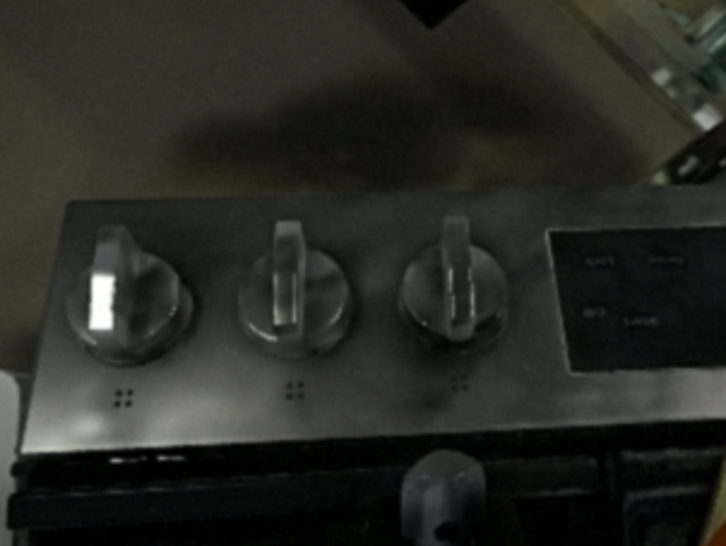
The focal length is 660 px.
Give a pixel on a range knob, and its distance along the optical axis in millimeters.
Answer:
[121,328], 299 millimeters

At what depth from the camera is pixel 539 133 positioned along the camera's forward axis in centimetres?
131.5

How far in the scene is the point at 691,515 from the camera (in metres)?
0.274

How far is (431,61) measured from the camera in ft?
4.458

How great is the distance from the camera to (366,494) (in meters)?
0.276

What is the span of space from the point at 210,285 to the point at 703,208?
26.5 centimetres

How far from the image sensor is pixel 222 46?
4.532ft

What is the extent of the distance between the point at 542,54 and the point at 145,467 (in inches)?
50.11

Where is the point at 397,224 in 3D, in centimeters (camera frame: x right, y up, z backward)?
(1.9, 2.5, -34.9)

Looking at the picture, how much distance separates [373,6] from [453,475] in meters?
1.433

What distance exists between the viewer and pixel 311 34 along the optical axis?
1.381 meters

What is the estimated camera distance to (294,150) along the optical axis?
1.326 metres

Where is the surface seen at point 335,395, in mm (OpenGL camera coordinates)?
(-12, -57, -307)

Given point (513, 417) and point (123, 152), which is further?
point (123, 152)

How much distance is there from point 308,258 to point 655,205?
19.0cm

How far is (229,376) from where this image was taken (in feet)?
1.031

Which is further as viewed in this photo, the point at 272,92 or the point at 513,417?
the point at 272,92

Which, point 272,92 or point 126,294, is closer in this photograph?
point 126,294
